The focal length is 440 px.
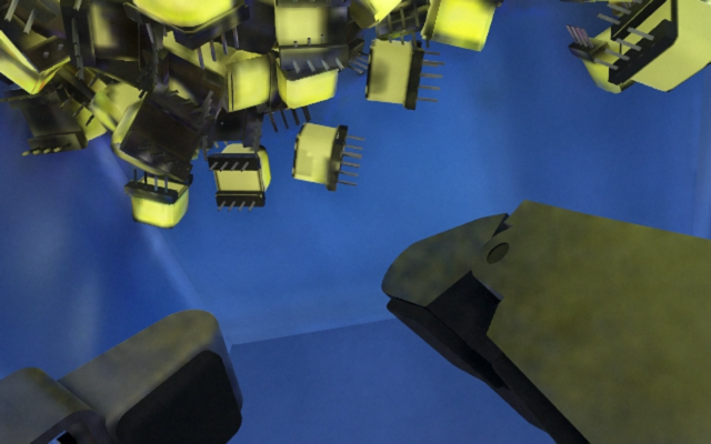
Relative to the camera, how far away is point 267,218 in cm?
18.0

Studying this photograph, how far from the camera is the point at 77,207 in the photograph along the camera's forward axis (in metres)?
0.149

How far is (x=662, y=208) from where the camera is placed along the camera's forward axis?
164 mm

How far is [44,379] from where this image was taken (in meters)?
0.075

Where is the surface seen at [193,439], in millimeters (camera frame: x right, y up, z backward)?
(-31, -41, -84)

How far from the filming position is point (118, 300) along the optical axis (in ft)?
0.521

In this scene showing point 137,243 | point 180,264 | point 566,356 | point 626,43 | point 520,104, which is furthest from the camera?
point 180,264

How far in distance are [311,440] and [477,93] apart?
0.141 m

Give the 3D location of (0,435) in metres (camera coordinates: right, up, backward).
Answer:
(-0.052, -0.031, -0.064)

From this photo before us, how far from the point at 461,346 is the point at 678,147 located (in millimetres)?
131

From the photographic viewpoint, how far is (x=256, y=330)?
0.213 m

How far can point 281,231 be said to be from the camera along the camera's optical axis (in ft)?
0.599

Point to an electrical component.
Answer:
[200,29]

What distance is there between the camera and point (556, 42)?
5.44 inches

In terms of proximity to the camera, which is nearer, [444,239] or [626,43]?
[444,239]

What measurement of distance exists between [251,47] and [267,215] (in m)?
0.079

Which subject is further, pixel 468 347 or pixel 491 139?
pixel 491 139

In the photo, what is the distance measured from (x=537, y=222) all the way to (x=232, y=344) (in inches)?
7.39
